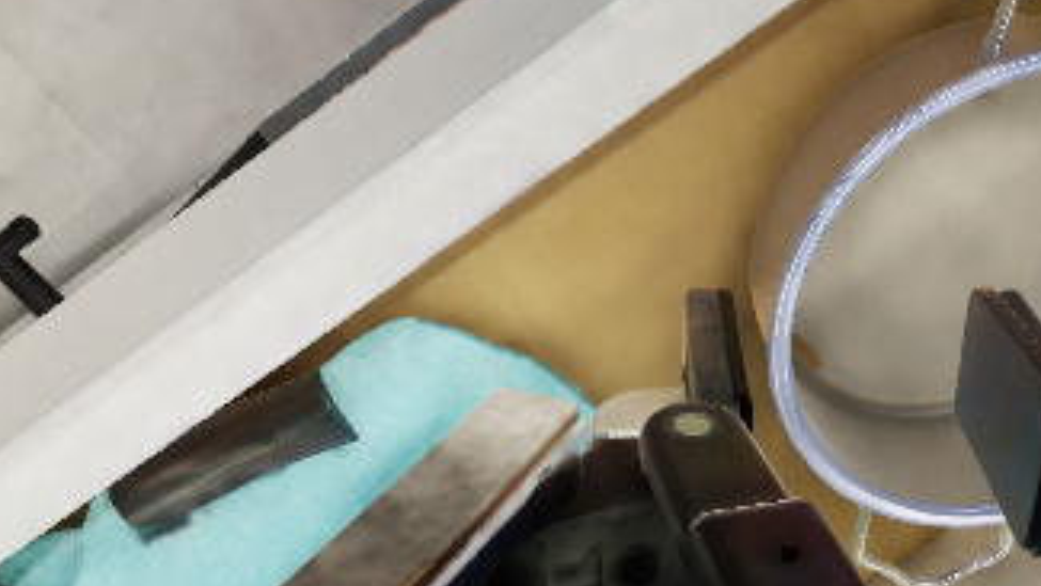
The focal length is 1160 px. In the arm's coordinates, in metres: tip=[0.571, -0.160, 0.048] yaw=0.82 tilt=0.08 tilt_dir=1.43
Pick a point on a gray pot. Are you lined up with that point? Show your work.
Gray pot: at (860, 225)
Where the gripper would land: (778, 225)
Error right in the image ≈ 0.016 m
Error up in the image ≈ -0.001 m
Image right, in the arm's axes = (cos(yaw), sin(yaw)) = (cos(0.82), sin(0.82)) = (0.682, 0.731)
Image up, in the arm's axes = (-sin(yaw), cos(yaw)) = (-0.731, 0.682)
Move = error right · image right + error up · image up = 0.016 · (0.682, 0.731) + (-0.001) · (-0.731, 0.682) = (0.012, 0.011) m
New position = tip + move = (0.571, -0.160) + (0.012, 0.011) = (0.583, -0.149) m
Distance to move = √(0.012² + 0.011²) = 0.016 m
Lined up (within 0.02 m)? 0.016 < 0.02, so yes
